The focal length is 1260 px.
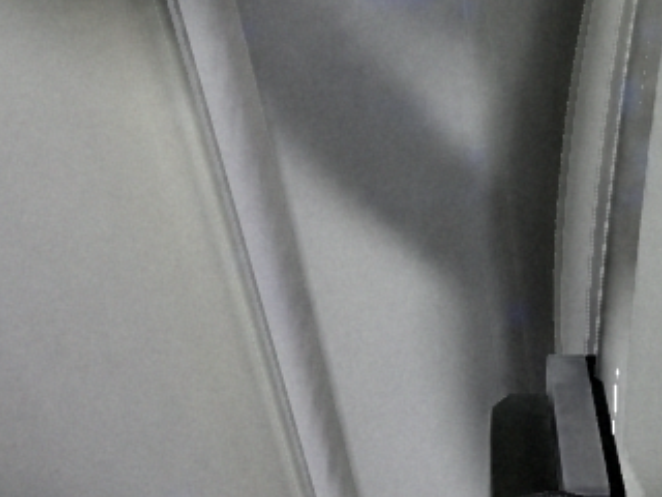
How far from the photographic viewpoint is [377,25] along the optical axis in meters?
0.164

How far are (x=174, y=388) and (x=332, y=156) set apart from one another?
0.257ft

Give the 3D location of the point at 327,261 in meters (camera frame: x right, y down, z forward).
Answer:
(0.000, 0.002, 0.198)

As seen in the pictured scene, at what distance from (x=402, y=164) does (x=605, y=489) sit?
66 mm

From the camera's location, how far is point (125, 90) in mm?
197

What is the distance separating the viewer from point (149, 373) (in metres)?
0.245

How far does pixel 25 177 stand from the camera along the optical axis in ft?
0.729

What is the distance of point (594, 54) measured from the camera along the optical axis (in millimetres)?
184

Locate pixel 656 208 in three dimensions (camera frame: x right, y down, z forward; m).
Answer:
(0.060, -0.007, 0.227)

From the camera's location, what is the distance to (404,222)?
185mm

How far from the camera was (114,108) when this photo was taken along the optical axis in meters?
0.201

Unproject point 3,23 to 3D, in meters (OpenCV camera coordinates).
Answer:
(-0.050, -0.035, 0.200)

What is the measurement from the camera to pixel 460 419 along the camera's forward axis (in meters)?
0.209

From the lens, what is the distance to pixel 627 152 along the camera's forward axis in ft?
0.467

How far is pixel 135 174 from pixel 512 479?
9.6 cm

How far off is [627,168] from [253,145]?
9.6cm

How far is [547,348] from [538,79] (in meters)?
0.048
